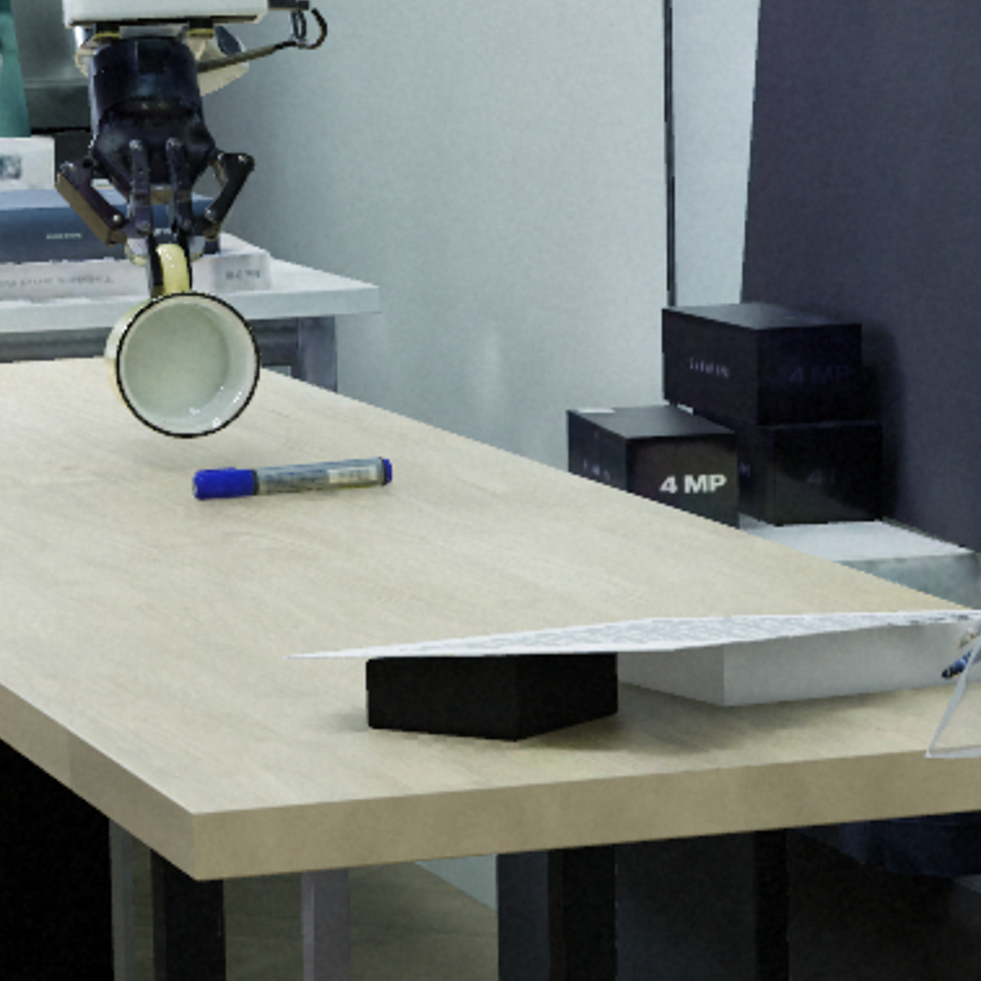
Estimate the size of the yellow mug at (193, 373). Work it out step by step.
Physical span ≈ 10.6 cm
Endpoints: (133, 306), (235, 420)
Apparent span = √((235 − 133)² + (420 − 306)²) = 153 px
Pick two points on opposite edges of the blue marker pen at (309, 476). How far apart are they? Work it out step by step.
Physical span ≈ 9.1 cm
Endpoints: (251, 481), (391, 471)
Apparent span = √((391 − 251)² + (481 − 471)²) = 140 px
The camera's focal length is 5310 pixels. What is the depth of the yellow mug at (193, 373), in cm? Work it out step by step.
Distance = focal length × physical span / apparent span = 5310 × 10.6 / 153 = 367.9 cm
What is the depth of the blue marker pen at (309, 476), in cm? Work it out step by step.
Distance = focal length × physical span / apparent span = 5310 × 9.1 / 140 = 345.1 cm
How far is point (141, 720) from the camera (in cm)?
250.7
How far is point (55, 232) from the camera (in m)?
4.320
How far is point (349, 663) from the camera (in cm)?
265.0
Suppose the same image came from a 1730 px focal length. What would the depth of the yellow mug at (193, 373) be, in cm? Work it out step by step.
Distance = focal length × physical span / apparent span = 1730 × 10.6 / 153 = 119.9 cm
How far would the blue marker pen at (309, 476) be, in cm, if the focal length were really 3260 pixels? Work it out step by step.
Distance = focal length × physical span / apparent span = 3260 × 9.1 / 140 = 211.9 cm
